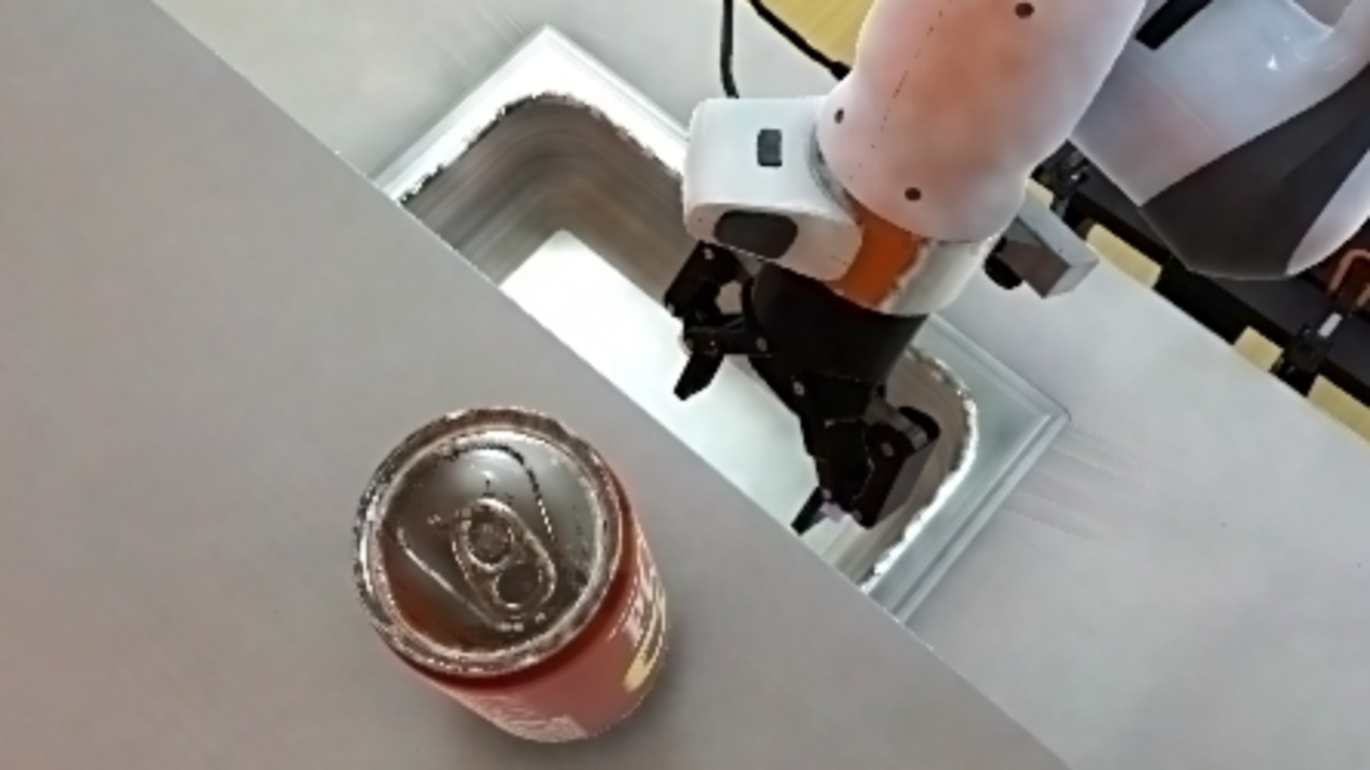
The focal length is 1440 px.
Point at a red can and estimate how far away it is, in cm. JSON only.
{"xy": [494, 512], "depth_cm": 28.4}
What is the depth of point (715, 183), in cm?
55.6
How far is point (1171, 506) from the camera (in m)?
0.917
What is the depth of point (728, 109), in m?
0.585
